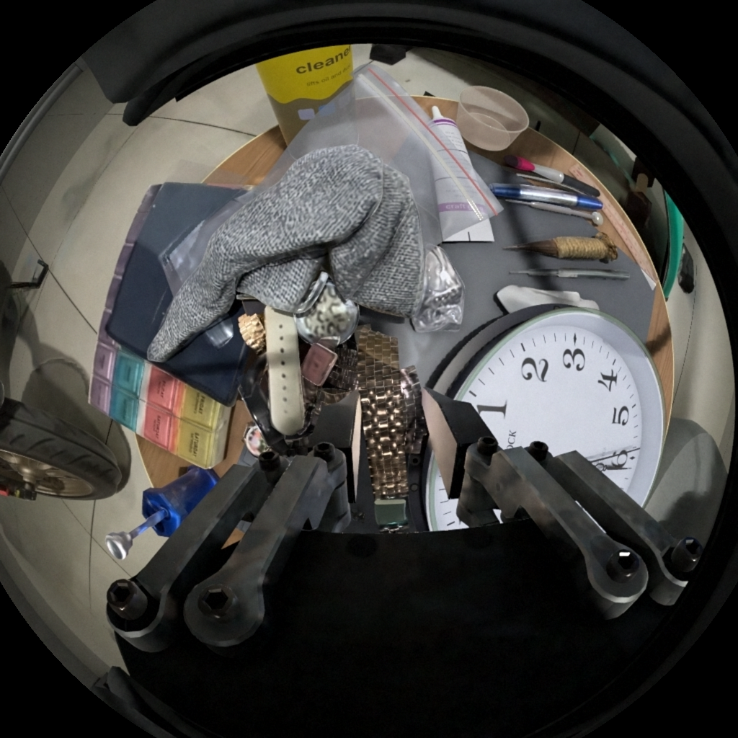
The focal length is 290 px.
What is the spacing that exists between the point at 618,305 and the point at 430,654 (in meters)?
0.309

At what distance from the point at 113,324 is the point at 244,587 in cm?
26.1

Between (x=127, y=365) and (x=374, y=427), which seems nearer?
(x=374, y=427)

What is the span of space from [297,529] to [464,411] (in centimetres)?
6.7

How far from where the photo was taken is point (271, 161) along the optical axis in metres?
0.211

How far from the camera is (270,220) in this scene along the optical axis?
0.122 meters

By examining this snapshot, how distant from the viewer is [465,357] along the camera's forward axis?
0.596ft

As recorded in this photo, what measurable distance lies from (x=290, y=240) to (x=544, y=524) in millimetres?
134

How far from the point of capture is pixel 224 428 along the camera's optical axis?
199mm

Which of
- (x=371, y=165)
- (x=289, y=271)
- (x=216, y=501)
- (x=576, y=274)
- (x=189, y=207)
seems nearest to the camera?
(x=216, y=501)

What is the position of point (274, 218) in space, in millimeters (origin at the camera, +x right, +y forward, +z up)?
(-45, 122, 72)

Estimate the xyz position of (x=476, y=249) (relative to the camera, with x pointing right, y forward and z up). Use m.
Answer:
(0.085, 0.207, 0.094)

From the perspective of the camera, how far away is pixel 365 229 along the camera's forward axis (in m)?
0.128

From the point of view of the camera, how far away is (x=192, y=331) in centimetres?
16.3

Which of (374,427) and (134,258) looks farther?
(134,258)

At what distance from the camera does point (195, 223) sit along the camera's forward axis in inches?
6.90

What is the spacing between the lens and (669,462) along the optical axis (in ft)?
0.775

